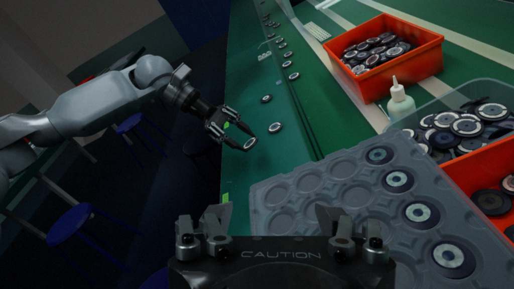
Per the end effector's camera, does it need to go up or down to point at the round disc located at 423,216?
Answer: down
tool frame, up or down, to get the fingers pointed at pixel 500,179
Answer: down
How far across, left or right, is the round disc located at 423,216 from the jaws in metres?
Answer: right by 0.190 m
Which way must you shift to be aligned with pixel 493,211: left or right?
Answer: right
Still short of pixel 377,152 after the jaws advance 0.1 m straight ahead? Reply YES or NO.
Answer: YES
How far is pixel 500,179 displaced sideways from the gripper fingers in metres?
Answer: right by 0.361 m
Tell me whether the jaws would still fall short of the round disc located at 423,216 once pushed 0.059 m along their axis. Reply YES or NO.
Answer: YES
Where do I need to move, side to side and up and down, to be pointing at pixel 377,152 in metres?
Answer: right by 0.177 m / up by 0.016 m
